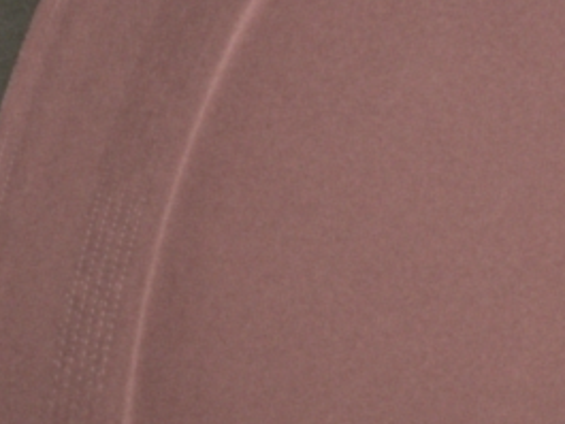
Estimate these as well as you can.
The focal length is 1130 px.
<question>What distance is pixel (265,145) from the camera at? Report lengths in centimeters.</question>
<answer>~12.4 cm</answer>
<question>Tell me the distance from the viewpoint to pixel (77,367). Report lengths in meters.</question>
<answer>~0.089 m</answer>
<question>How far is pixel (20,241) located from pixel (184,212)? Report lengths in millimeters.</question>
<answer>~37 mm</answer>
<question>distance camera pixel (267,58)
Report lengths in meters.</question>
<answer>~0.120 m</answer>
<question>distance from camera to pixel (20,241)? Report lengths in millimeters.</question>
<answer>~78 mm</answer>
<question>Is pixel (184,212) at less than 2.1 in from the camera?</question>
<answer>no</answer>
